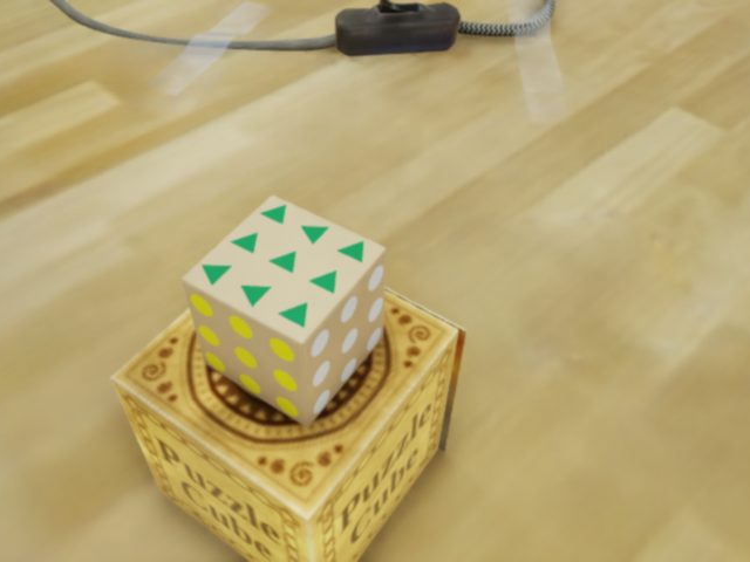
Q: how far away is the black switch at (355, 31) from the camera in this shot
A: Approximately 34.8 centimetres
Q: Whats the length of the black switch at (355, 31)
A: Approximately 6.1 centimetres
Q: With the gripper opened to 3 centimetres, will the black switch at (355, 31) fit between the fingers? Return a boolean.
A: True
